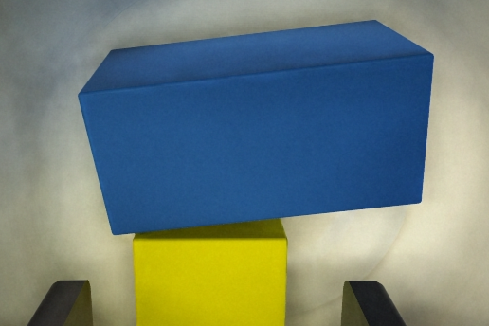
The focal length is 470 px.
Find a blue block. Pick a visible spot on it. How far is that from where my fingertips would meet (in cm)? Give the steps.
Where the fingertips would meet: at (218, 322), depth: about 9.1 cm
Blue block: at (217, 120), depth: about 8.1 cm
Forward = object depth - fingertip depth = 8.1 - 9.1 = -1.0 cm
Right of the fingertips: about 0.0 cm
Down from the fingertips: about -3.9 cm
Distance = sqrt(forward^2 + right^2 + down^2) = sqrt((-1.0)^2 + 0.0^2 + (-3.9)^2) = 4.0 cm
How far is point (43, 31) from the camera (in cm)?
9.2
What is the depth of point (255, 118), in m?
0.08
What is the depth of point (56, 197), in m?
0.11
